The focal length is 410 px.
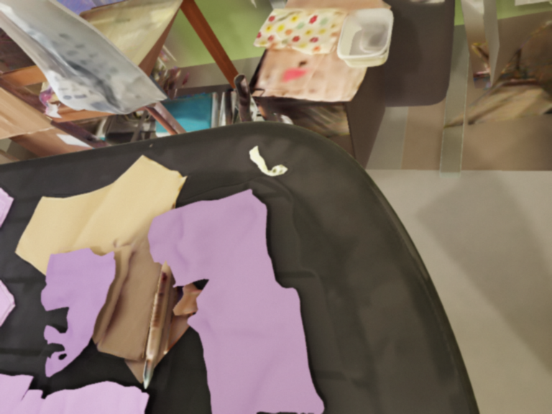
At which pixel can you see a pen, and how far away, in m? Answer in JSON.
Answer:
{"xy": [152, 353], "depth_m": 0.402}

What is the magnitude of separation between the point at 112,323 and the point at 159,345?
7.2cm

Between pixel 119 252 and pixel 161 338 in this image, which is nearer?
pixel 161 338

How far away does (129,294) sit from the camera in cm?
45.4

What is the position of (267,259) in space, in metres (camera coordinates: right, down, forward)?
(-0.008, 0.051, 0.399)

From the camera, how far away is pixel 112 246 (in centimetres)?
49.2

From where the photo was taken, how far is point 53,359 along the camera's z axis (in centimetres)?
45.2

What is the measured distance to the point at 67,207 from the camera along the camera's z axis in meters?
0.541

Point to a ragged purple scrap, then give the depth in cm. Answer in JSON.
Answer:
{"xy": [85, 292], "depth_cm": 46.4}

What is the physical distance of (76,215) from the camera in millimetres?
530

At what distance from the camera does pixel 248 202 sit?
433 millimetres

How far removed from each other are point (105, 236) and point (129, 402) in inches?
7.74

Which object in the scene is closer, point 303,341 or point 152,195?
point 303,341

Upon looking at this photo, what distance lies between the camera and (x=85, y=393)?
419 mm

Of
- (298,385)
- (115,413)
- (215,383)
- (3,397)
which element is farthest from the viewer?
(3,397)

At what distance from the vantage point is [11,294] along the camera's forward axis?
20.90 inches

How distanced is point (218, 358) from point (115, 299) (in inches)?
5.99

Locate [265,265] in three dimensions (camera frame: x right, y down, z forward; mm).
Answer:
(-10, 56, 397)

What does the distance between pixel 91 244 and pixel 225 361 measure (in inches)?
9.42

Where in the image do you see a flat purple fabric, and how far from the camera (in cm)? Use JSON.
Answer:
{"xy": [236, 351], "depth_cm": 37.7}
